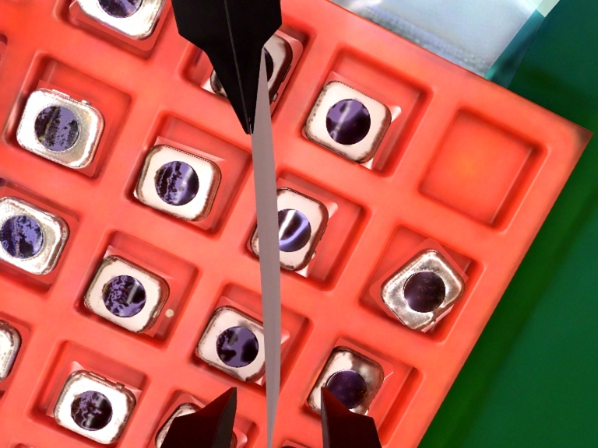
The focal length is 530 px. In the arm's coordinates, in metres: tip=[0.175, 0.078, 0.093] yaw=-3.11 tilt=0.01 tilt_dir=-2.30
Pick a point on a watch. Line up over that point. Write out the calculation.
Watch: pixel (96, 397)
Going straight down, the gripper lands at: (286, 285)
Offset right in the image ≈ -0.116 m
Offset up in the image ≈ -0.070 m
Image right, in the arm's axes = (cos(yaw), sin(yaw)) = (cos(-3.11), sin(-3.11)) = (-1.000, -0.032)
Image up, in the arm's axes = (-sin(yaw), cos(yaw)) = (0.032, -1.000)
Move = offset right × image right + offset up × image up = -0.116 × (-1.000, -0.032) + (-0.070) × (0.032, -1.000) = (0.114, 0.074) m
Target = tip + move = (0.175, 0.078) + (0.114, 0.074) = (0.289, 0.152) m
Distance to move = √(0.114² + 0.074²) = 0.136 m
Already lined up (within 0.02 m)? 0.136 ≥ 0.02, so no
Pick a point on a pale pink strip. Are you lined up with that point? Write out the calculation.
Pale pink strip: pixel (264, 131)
Going straight down, the gripper lands at: (286, 285)
Offset right in the image ≈ -0.006 m
Offset up in the image ≈ 0.086 m
Image right, in the arm's axes = (cos(yaw), sin(yaw)) = (cos(-3.11), sin(-3.11)) = (-1.000, -0.032)
Image up, in the arm's axes = (-sin(yaw), cos(yaw)) = (0.032, -1.000)
Move = offset right × image right + offset up × image up = -0.006 × (-1.000, -0.032) + 0.086 × (0.032, -1.000) = (0.009, -0.086) m
Target = tip + move = (0.175, 0.078) + (0.009, -0.086) = (0.184, -0.008) m
Distance to move = √(0.009² + (-0.086)²) = 0.086 m
Lined up (within 0.02 m)? 0.086 ≥ 0.02, so no
